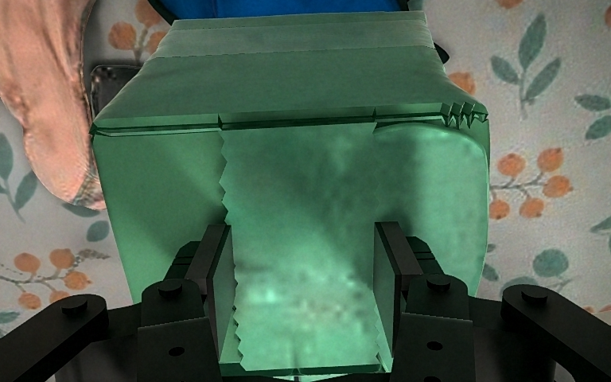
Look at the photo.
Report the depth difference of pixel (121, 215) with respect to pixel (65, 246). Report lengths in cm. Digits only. -31.7
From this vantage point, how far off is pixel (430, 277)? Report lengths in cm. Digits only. 11.5
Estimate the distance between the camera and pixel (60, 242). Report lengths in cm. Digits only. 47.1
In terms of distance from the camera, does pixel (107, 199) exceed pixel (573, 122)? No.
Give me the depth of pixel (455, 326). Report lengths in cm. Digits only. 9.0
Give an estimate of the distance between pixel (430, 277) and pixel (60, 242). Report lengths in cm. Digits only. 43.1
